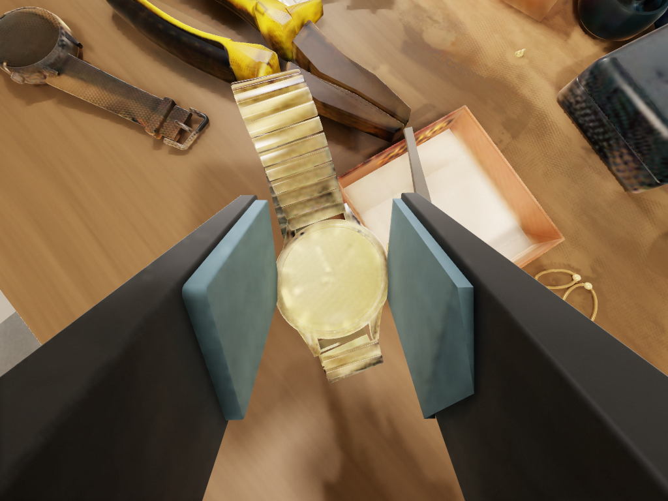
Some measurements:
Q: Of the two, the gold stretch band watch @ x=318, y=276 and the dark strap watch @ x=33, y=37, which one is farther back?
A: the dark strap watch
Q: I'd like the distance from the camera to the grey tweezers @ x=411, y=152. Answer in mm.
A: 137 mm
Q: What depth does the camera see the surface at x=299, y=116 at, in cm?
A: 6.4 cm
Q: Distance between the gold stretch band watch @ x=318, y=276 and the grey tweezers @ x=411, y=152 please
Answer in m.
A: 0.097 m
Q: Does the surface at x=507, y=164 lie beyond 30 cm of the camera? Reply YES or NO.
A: NO
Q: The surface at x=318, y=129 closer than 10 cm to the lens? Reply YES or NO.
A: YES
